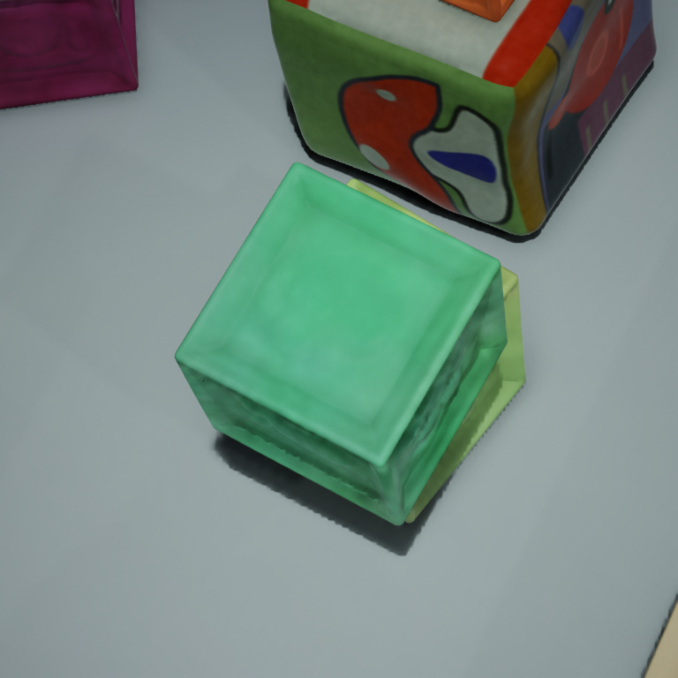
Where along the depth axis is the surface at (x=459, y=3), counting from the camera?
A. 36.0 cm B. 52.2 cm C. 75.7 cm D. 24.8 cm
B
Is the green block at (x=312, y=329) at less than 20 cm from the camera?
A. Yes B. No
B
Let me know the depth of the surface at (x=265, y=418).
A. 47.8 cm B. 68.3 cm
A
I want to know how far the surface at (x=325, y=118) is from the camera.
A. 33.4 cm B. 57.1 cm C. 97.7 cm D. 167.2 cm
B
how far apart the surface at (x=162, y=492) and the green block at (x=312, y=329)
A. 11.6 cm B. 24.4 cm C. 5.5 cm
A
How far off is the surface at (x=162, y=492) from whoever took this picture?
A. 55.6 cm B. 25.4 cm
A
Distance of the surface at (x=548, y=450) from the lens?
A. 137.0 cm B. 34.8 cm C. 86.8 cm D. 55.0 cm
D
